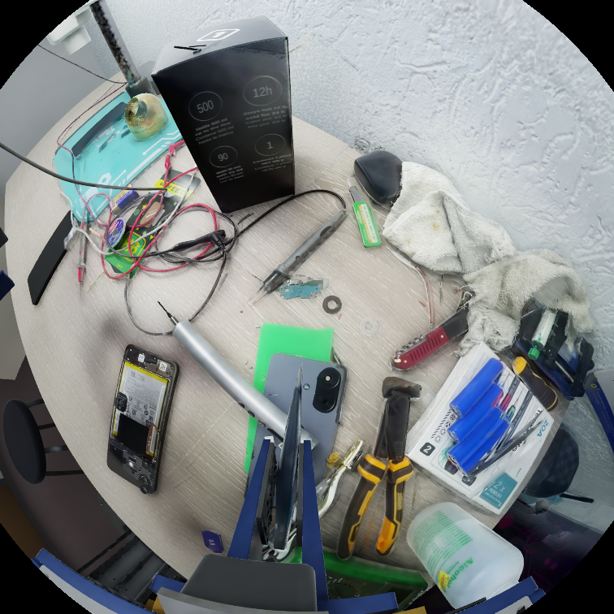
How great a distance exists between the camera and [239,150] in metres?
0.194

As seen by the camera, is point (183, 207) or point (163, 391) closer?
point (163, 391)

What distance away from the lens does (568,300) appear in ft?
0.580

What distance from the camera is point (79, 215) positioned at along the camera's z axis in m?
0.270

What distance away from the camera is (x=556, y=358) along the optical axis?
205 mm

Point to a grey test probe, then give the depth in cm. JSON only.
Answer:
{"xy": [305, 244], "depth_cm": 25.9}

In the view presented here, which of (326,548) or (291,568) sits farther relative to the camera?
(326,548)

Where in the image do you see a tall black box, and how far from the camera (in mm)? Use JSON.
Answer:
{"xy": [226, 144], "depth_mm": 183}

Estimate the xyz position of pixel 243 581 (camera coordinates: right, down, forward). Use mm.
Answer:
(-11, 49, 26)

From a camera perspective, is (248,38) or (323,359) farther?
(323,359)

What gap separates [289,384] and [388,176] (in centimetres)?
24.1

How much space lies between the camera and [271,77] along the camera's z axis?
0.132m

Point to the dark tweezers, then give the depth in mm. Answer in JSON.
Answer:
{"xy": [287, 469], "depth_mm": 122}

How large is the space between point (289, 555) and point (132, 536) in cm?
78.2

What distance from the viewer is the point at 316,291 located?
0.255 meters

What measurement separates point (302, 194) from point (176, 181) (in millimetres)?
177

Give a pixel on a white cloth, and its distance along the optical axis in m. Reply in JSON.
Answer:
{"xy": [488, 257], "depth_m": 0.215}

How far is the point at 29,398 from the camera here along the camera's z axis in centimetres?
88.1

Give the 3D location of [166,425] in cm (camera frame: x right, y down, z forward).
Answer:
(-14.6, 12.4, 22.2)

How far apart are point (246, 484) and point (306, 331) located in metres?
0.167

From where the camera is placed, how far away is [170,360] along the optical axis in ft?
0.770
